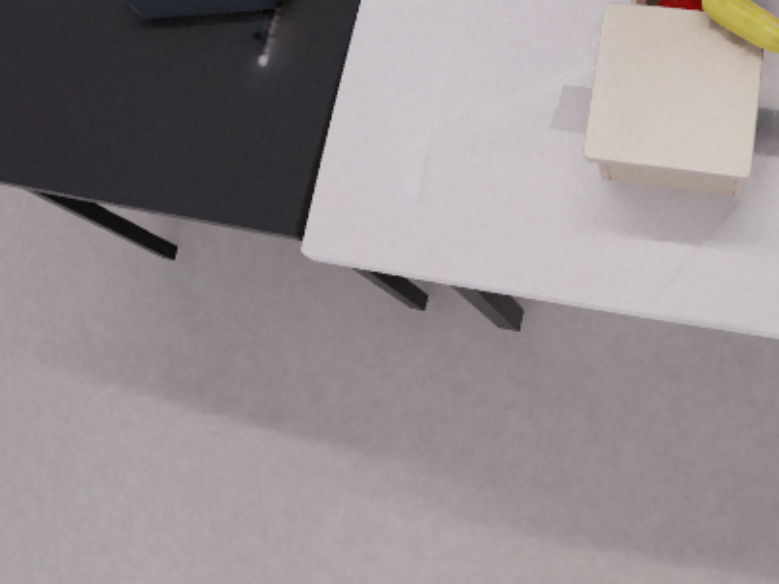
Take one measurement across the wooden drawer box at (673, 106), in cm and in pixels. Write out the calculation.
Real span ≈ 17.0 cm
Edges: (663, 186), (687, 9)
Apparent span = sqrt((687 - 663)^2 + (186 - 9)^2) = 179 px
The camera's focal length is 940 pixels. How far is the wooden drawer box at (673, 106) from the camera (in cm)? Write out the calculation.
Distance from the camera = focal length * real span / apparent span = 940 * 17.0 / 179 = 89.3 cm
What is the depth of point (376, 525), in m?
1.57
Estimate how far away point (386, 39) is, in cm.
100.7
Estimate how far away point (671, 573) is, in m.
1.46
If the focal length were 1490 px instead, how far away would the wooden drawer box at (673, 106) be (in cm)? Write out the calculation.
Distance from the camera = focal length * real span / apparent span = 1490 * 17.0 / 179 = 141.5 cm
